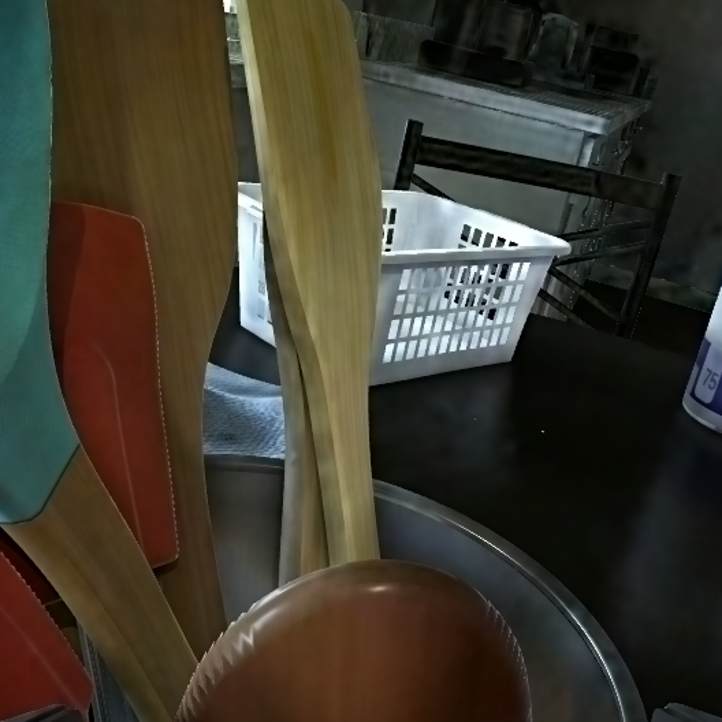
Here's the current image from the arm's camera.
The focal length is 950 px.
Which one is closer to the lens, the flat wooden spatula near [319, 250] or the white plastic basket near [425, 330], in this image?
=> the flat wooden spatula
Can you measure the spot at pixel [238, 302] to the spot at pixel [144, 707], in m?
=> 0.705 m
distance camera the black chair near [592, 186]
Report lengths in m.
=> 1.491 m
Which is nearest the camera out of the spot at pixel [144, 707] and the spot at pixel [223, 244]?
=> the spot at pixel [144, 707]
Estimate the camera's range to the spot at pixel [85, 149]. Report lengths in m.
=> 0.218 m
